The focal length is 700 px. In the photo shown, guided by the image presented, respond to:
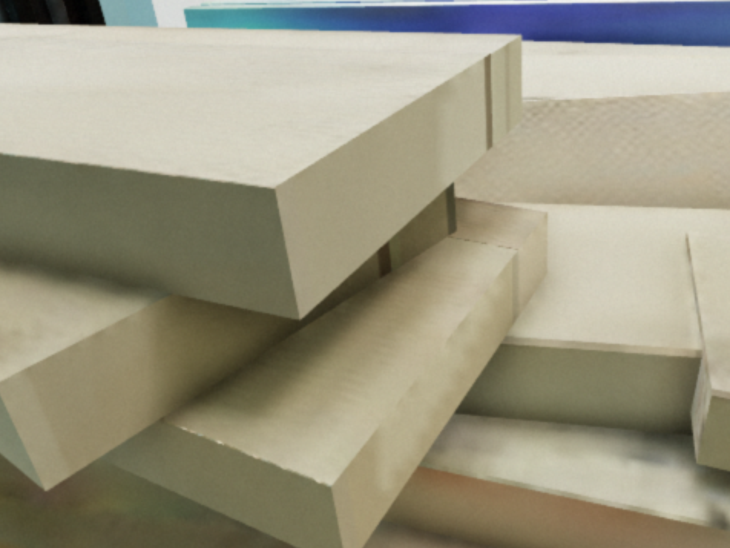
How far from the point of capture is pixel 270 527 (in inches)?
3.68

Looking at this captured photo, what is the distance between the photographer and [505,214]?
139 mm

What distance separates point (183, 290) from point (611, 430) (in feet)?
0.275

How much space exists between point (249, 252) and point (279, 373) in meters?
0.026

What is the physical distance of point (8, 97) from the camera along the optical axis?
122 millimetres

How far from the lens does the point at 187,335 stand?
0.313ft

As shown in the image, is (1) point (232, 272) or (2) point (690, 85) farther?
(2) point (690, 85)

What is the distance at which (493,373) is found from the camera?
0.431 feet

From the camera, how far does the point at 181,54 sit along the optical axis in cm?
14.1

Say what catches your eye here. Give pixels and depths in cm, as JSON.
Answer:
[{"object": "pale wooden board", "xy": [312, 140], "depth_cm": 8.7}]

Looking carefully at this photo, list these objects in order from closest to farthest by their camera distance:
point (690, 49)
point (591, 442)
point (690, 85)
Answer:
point (591, 442) < point (690, 85) < point (690, 49)

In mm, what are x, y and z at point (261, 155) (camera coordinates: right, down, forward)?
(-12, -14, 84)

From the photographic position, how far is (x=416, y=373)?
9.7 cm

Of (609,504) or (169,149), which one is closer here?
(169,149)

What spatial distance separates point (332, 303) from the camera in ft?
0.375

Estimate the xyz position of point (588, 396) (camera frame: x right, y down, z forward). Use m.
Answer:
(0.042, 0.023, 0.127)

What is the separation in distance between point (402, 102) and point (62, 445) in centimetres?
6.1

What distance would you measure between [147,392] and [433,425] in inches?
1.57
